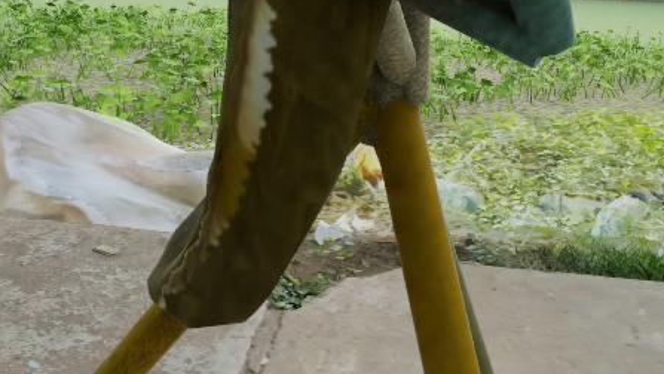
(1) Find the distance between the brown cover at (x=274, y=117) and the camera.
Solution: Looks like 31.8 centimetres.
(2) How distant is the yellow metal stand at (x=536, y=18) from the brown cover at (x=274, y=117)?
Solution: Estimated: 11.6 centimetres.
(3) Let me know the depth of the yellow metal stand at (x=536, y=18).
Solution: Depth: 26.2 centimetres.
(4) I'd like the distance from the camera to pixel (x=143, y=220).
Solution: 132.7 centimetres.
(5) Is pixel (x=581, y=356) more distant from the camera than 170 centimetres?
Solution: no
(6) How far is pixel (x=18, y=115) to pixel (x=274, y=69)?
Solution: My estimate is 119.3 centimetres.
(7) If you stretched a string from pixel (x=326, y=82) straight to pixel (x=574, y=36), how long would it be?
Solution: My estimate is 10.1 centimetres.
